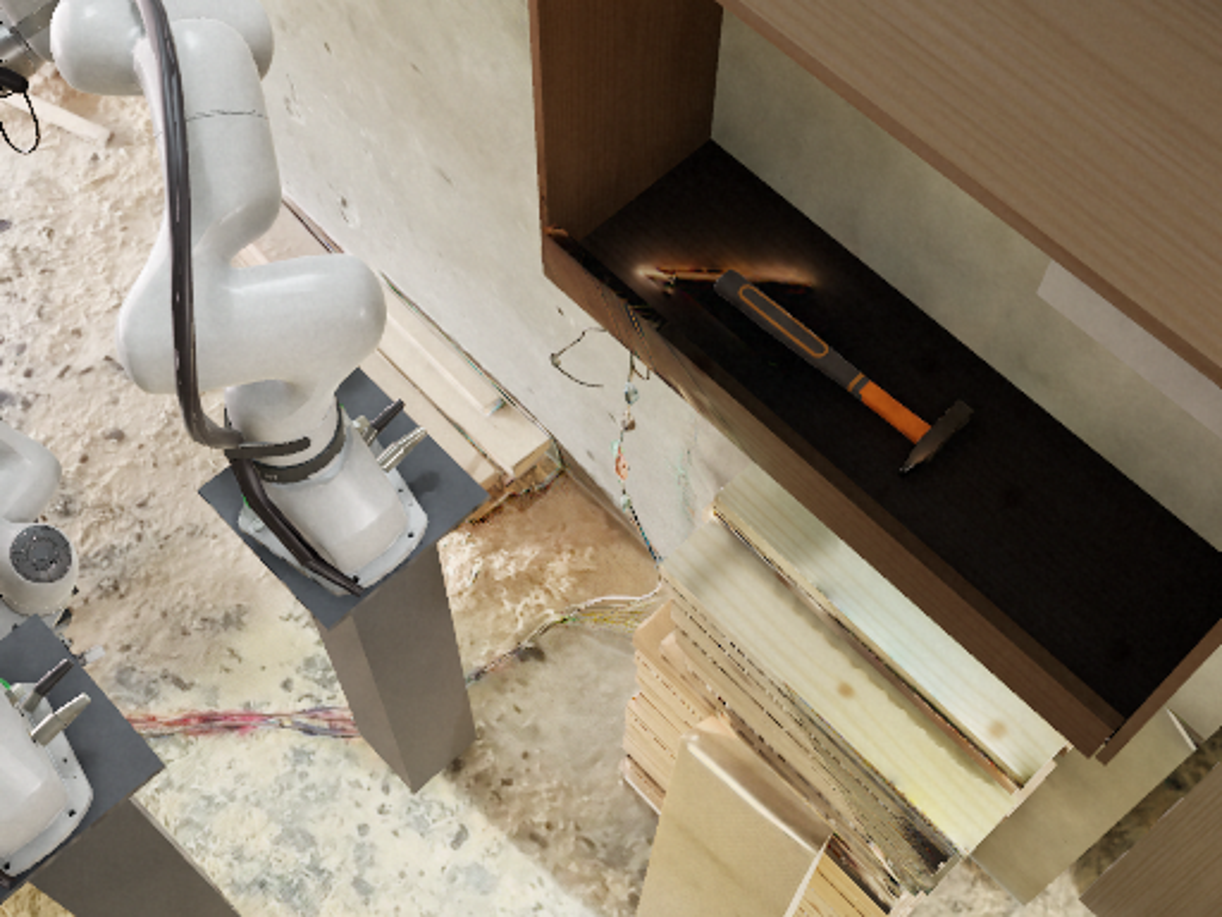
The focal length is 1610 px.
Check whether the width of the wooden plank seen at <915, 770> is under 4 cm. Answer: No
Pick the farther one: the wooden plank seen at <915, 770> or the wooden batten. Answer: The wooden batten sits farther back.
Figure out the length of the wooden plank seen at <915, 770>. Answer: I make the wooden plank seen at <915, 770> about 47 cm.
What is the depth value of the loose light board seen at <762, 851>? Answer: It's roughly 205 cm from the lens.
